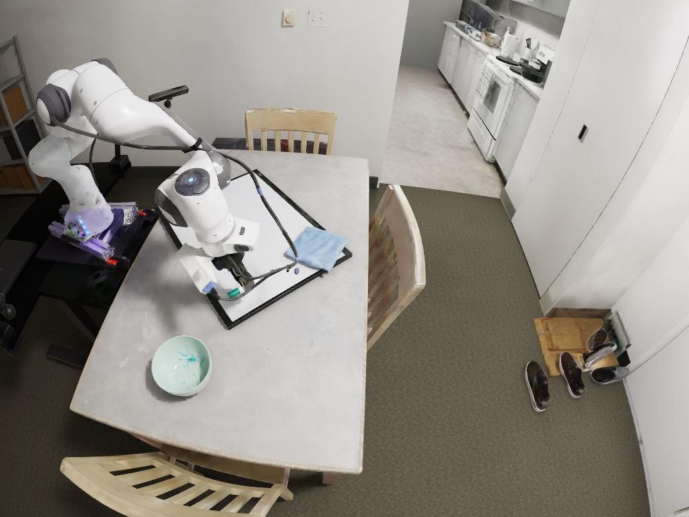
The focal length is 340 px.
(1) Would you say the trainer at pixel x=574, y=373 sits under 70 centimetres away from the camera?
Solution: No
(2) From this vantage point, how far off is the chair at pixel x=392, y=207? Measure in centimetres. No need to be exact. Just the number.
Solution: 110
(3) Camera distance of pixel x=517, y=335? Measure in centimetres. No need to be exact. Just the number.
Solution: 177
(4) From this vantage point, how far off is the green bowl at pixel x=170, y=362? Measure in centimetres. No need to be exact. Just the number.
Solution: 74
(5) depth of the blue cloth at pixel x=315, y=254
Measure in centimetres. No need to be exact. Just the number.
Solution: 99
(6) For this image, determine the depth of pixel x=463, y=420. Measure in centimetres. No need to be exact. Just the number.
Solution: 143
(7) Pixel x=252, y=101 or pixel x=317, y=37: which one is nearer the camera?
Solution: pixel x=317, y=37
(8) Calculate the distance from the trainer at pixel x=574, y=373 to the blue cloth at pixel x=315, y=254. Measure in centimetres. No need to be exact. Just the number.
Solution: 157
